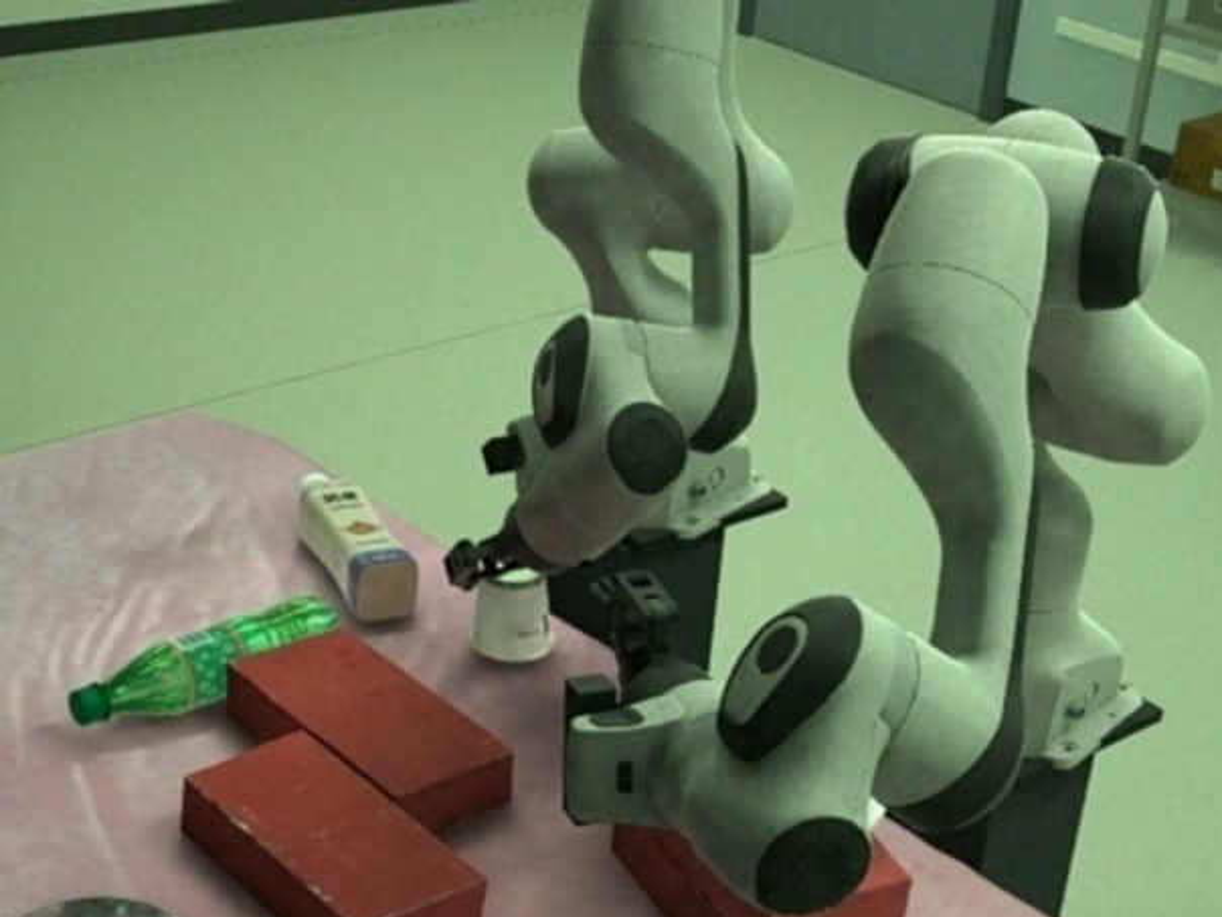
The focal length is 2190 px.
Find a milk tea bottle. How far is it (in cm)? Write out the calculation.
Pixel: (377, 588)
Opposite edges: (330, 569), (386, 530)
Size in the image = √((386 − 330)² + (569 − 530)²) = 68 px
Actual size ≈ 6.5 cm
Depth = focal length × actual size / size in the image = 2190 × 6.5 / 68 = 209.3 cm
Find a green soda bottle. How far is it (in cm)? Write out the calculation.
Pixel: (166, 679)
Opposite edges: (103, 699), (337, 621)
Size in the image = √((337 − 103)² + (699 − 621)²) = 247 px
Actual size ≈ 21.3 cm
Depth = focal length × actual size / size in the image = 2190 × 21.3 / 247 = 188.9 cm
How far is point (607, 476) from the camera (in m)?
1.683
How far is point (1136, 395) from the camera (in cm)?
171.9
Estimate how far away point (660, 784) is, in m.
1.309
